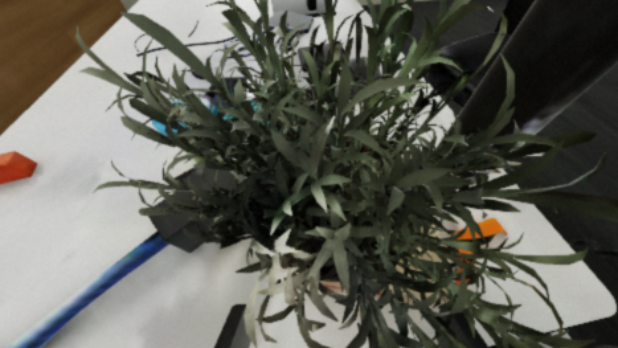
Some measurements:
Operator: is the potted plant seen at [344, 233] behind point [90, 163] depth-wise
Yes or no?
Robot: no
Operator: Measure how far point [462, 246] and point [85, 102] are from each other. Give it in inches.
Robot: 24 inches
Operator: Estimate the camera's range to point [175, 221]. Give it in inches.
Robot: 8 inches
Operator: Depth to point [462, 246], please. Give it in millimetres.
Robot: 59 millimetres
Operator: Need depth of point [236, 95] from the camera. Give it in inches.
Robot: 2 inches
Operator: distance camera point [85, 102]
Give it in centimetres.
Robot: 42 centimetres
